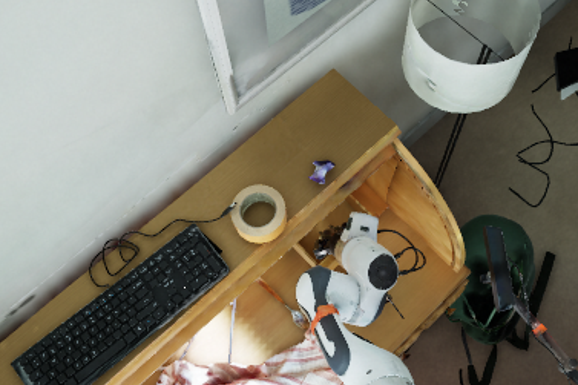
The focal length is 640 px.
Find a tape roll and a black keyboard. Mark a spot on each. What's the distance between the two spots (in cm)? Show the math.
Tape roll: pixel (269, 192), depth ≈ 138.7 cm
Black keyboard: pixel (100, 330), depth ≈ 130.4 cm
Difference in the image plane ≈ 43.6 cm
Depth difference = 138.7 - 130.4 = 8.3 cm
Total distance = √(difference in the image plane² + depth difference²) = √(43.6² + 8.3²) = 44.4 cm
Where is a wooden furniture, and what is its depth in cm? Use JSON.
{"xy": [397, 350], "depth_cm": 174.2}
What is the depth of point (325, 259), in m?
1.57
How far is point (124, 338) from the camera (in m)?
1.30
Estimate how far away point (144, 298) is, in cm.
132.7
